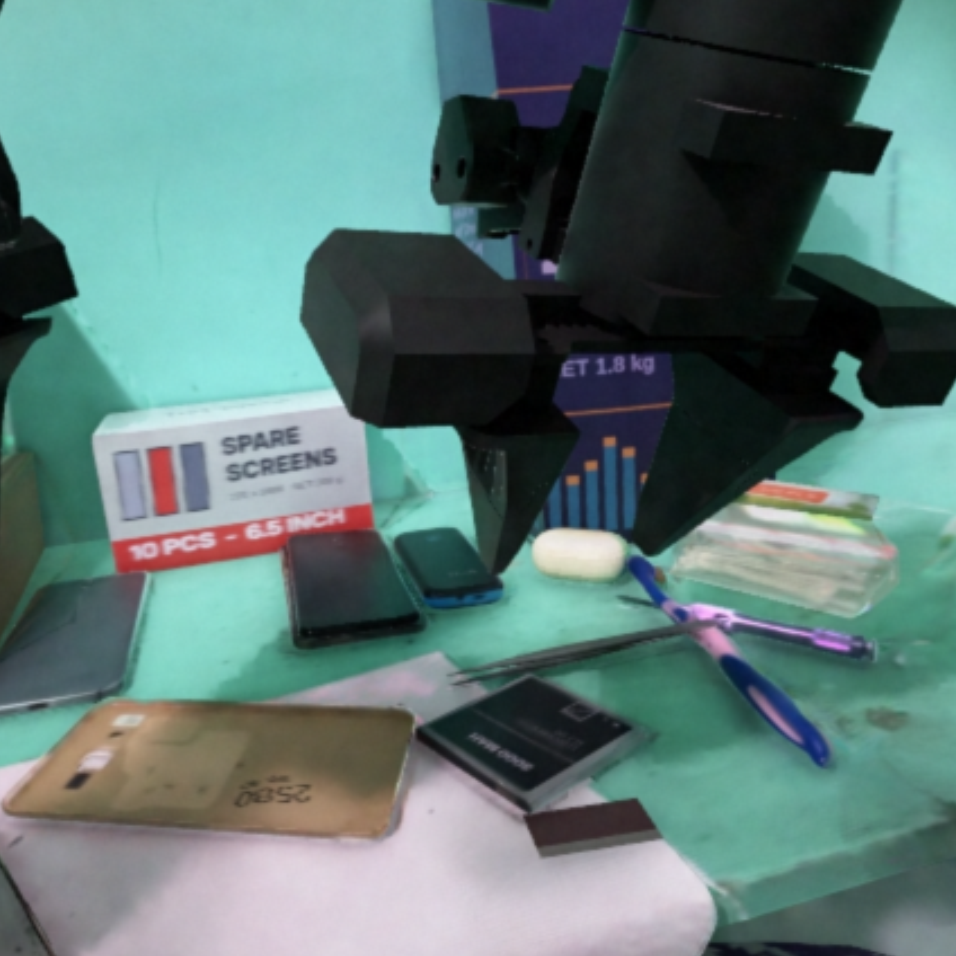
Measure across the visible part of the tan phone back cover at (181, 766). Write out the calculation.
Physical size ≈ 15.7 cm
Endpoints: (38, 761), (403, 774)
Size in pixels = √((403 − 38)² + (774 − 761)²) = 365 px
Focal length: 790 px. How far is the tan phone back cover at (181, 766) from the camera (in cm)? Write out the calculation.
Distance from the camera = focal length × physical size ÷ size in pixels = 790 × 15.7 ÷ 365 = 34.0 cm
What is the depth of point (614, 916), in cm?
23.9
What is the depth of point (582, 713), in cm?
33.7
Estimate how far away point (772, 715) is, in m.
0.323
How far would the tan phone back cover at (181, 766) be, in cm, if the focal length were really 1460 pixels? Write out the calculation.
Distance from the camera = focal length × physical size ÷ size in pixels = 1460 × 15.7 ÷ 365 = 62.8 cm
